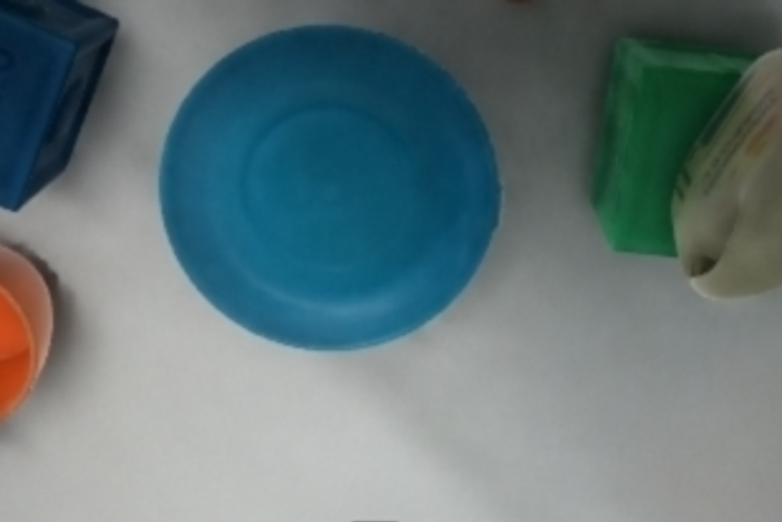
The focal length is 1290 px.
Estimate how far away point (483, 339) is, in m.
0.441
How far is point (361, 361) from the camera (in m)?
0.447
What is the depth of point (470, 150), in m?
0.369
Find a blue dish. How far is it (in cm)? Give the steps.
Location: (329, 210)
Edge pixels: (158, 187), (499, 187)
Apparent size = 499 - 158 = 341 px
True size ~ 9.8 cm
Depth = focal length * true size / apparent size = 1290 * 9.8 / 341 = 37.1 cm
